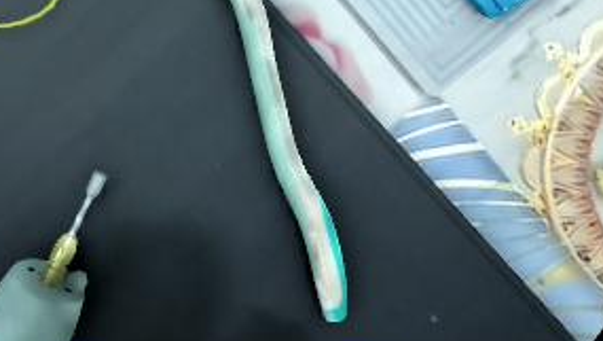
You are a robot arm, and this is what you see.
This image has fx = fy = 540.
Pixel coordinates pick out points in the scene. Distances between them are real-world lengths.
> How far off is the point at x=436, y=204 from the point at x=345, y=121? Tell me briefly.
About 4.5cm, straight-line.
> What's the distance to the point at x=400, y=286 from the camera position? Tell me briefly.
21.0cm or so.
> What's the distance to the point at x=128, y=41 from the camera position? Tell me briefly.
19.1cm from the camera.
